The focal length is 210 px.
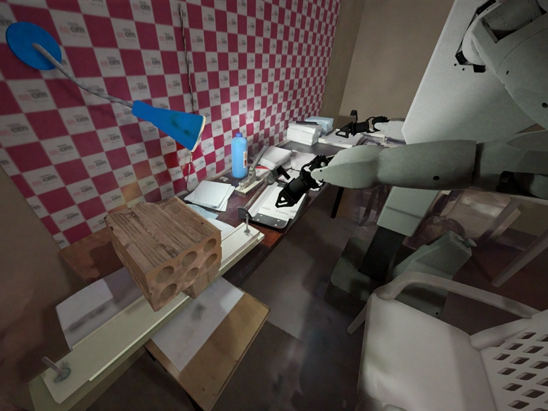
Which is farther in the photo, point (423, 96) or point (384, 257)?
point (384, 257)

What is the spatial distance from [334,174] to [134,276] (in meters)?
0.52

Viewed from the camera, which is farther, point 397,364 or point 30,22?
point 397,364

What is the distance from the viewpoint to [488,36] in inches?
21.81

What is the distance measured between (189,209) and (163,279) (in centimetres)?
15.0

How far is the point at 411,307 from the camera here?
3.379ft

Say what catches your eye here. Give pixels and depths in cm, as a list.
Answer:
- blue desk lamp (33, 48): 39.3 cm
- white plastic chair (437, 359): 86.5 cm
- clay brick (153, 259): 29.4 cm
- blue plastic bottle (237, 152): 98.2 cm

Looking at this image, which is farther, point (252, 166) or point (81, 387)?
point (252, 166)

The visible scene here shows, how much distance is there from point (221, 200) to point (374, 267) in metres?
0.98

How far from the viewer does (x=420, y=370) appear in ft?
2.71

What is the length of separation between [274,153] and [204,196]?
573mm

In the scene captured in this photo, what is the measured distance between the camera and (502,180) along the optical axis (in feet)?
1.39

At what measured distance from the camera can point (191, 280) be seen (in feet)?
1.19

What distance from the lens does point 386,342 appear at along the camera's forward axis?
2.917 ft

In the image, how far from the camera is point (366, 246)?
61.13 inches

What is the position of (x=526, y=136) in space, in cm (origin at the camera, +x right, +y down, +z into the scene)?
(40.7, -11.4, 39.2)

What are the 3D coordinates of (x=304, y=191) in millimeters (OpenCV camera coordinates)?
(89, -47, 693)

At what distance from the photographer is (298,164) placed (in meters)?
1.24
